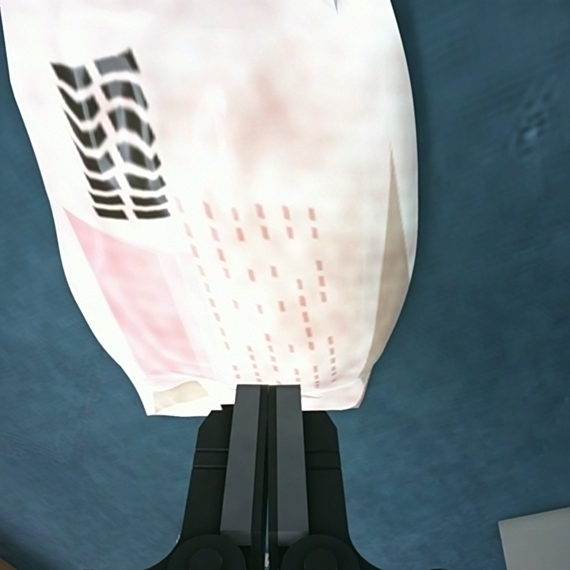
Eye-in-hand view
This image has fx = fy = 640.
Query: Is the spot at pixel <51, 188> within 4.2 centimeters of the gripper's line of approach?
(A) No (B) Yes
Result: (A) No
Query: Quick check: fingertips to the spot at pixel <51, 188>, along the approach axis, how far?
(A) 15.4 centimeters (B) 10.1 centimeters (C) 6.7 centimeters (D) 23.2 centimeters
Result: (C) 6.7 centimeters
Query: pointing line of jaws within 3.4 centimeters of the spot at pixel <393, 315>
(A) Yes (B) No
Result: (B) No
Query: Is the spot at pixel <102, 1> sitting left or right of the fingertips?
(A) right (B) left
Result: (B) left
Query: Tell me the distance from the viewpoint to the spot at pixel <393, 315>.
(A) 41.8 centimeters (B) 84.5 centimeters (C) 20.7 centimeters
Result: (C) 20.7 centimeters
